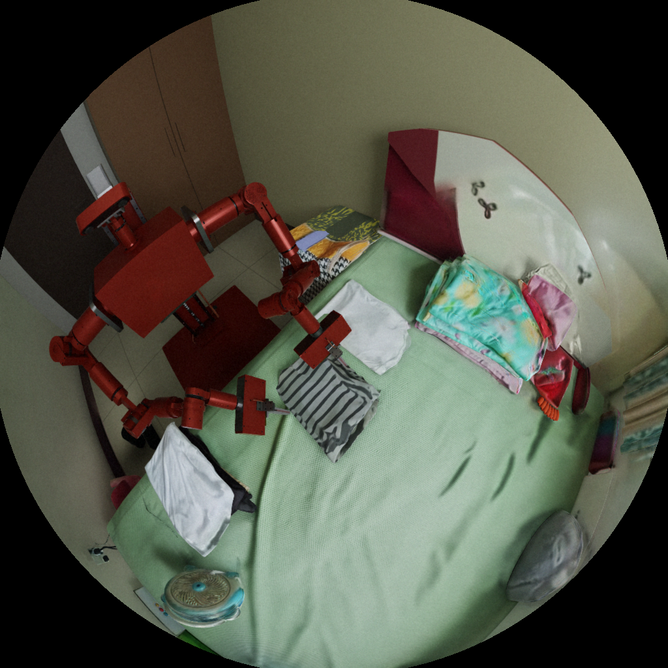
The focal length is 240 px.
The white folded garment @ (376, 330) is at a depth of 84.3 cm.
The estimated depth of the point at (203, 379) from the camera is 98.8 cm.
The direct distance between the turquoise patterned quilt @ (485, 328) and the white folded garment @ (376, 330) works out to 39.7 cm.
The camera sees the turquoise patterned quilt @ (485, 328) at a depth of 69.3 cm.
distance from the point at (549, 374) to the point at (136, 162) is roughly 248.6 cm
